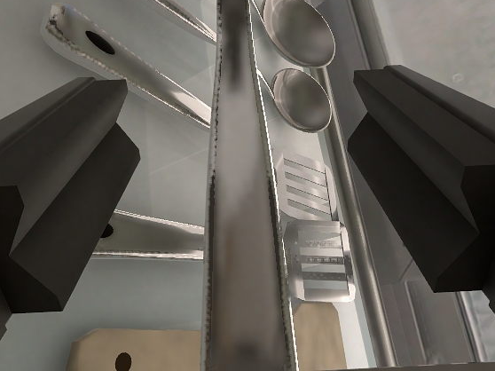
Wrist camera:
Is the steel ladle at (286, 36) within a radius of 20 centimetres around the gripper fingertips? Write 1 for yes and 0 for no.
0
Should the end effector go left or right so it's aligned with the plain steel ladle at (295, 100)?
right
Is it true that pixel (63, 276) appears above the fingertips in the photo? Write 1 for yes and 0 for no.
0
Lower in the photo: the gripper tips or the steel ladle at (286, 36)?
the gripper tips
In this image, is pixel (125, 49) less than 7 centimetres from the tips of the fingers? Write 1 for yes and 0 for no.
0
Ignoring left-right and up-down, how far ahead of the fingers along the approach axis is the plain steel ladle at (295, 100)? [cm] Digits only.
32.8
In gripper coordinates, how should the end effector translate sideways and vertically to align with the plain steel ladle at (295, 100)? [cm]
right 6.3 / down 9.7
